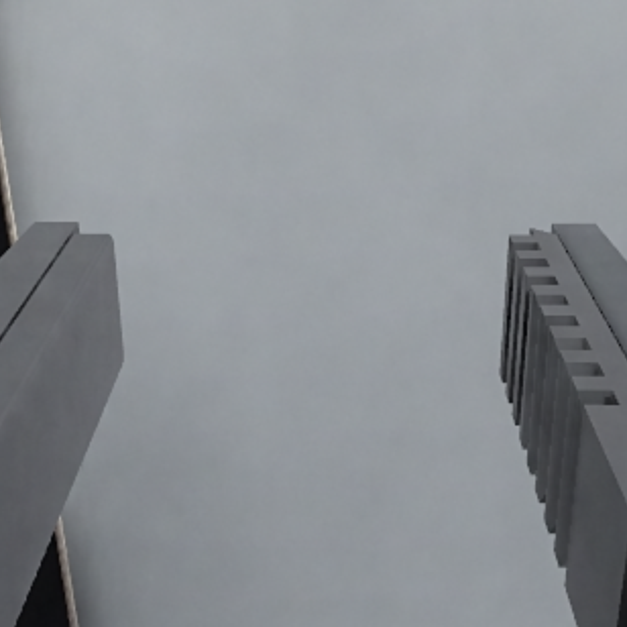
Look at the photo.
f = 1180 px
> The point at x=235, y=55 is how far from the camera? Measure in centimeters.
It's about 23.5 centimetres away.
> Which of the two, the point at x=587, y=381 or the point at x=21, y=167, is further from the camera?
The point at x=21, y=167 is further away.
> I'd like the distance from the camera to the point at x=389, y=532. Measure in centimeters.
25.1 centimetres, roughly.
> The point at x=235, y=55 from the point at x=222, y=90, distance? Measure in centimeters.
roughly 0.7 centimetres
> At what distance from the camera does the point at x=389, y=155 appear? Measure in centimeters.
Looks like 23.6 centimetres.
> The point at x=222, y=90 is how far from the camera? Measure in centimeters.
23.6 centimetres.
> Give me the range from the camera to the point at x=402, y=450. Measure in centimeters.
Approximately 24.7 centimetres.
> I want to know how far the point at x=389, y=155 is from the point at x=21, y=167. Measure in centimeters.
Just about 7.4 centimetres.
